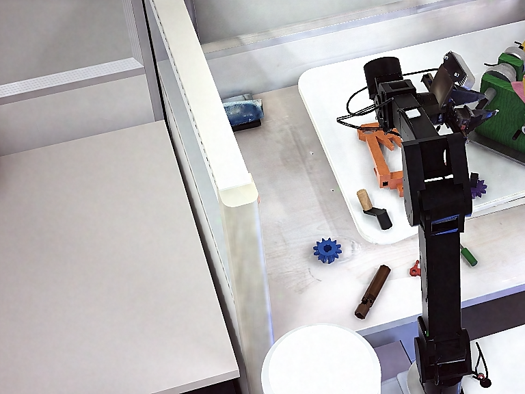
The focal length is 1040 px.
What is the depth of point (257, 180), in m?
1.969
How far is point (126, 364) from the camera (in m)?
1.712
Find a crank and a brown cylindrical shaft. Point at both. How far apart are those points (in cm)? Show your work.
Crank: at (383, 224), depth ≈ 180.7 cm
Brown cylindrical shaft: at (381, 281), depth ≈ 180.0 cm
Difference in the image plane ≈ 10.0 cm
Depth difference = 180.7 - 180.0 = 0.7 cm
Distance = √(difference in the image plane² + depth difference²) = √(10.0² + 0.7²) = 10.0 cm
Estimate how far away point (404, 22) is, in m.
2.092
